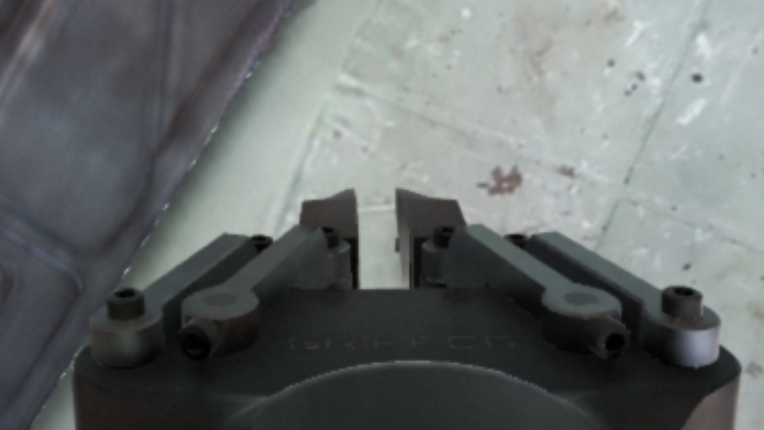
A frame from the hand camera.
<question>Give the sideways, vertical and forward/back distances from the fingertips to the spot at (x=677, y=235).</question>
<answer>95 millimeters right; 21 millimeters down; 32 millimeters forward</answer>
